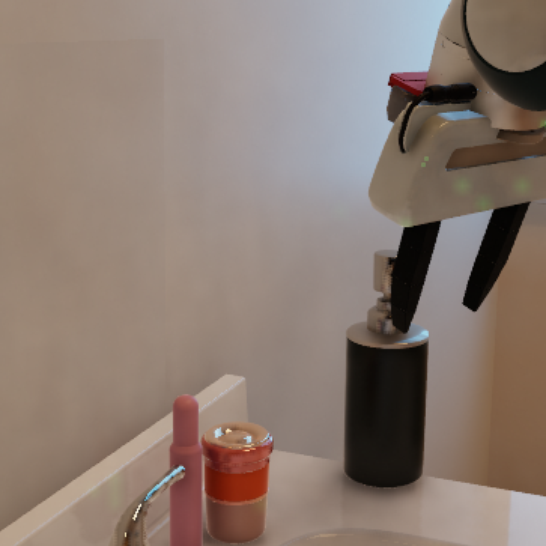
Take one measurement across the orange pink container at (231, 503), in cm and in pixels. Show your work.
Real size ≈ 4.2 cm
Edges: (206, 503), (267, 503)
Apparent size = 267 − 206 = 61 px
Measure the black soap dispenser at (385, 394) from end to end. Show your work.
Real size ≈ 12.1 cm
Edges: (383, 487), (387, 334)
Apparent size = √((387 − 383)² + (487 − 334)²) = 153 px
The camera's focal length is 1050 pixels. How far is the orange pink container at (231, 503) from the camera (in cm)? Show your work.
Depth = focal length × real size / apparent size = 1050 × 4.2 / 61 = 72.3 cm
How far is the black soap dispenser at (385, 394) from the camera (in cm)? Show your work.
Depth = focal length × real size / apparent size = 1050 × 12.1 / 153 = 83.0 cm
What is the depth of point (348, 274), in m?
1.20
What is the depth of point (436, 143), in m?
0.65
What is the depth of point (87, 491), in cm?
66.8
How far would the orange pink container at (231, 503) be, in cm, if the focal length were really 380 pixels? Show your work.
Depth = focal length × real size / apparent size = 380 × 4.2 / 61 = 26.2 cm
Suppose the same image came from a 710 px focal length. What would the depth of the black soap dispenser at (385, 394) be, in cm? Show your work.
Depth = focal length × real size / apparent size = 710 × 12.1 / 153 = 56.2 cm
